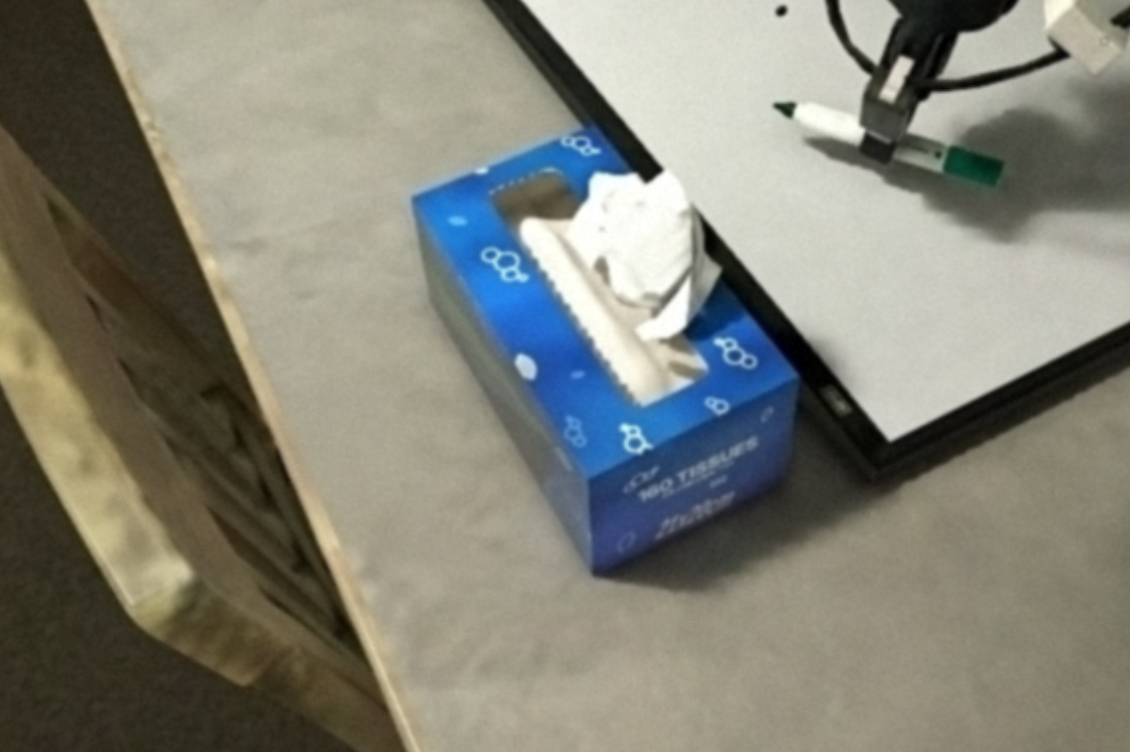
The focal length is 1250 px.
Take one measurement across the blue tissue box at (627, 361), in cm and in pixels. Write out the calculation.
True size ≈ 23.7 cm
Edge pixels: (508, 159), (718, 514)
Size in the image = √((718 − 508)² + (514 − 159)²) = 412 px
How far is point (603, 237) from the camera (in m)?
0.695
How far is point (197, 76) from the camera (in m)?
0.950
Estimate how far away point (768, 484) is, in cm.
69.2
